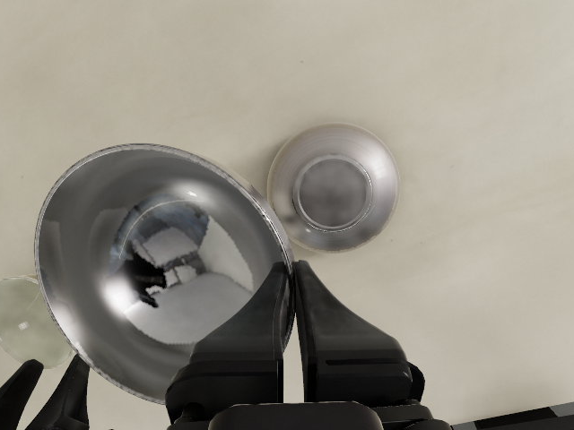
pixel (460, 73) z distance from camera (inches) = 8.8
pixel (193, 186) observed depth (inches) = 5.9
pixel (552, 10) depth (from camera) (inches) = 8.0
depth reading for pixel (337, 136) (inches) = 7.8
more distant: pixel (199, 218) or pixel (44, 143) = pixel (44, 143)
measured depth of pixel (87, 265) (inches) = 5.7
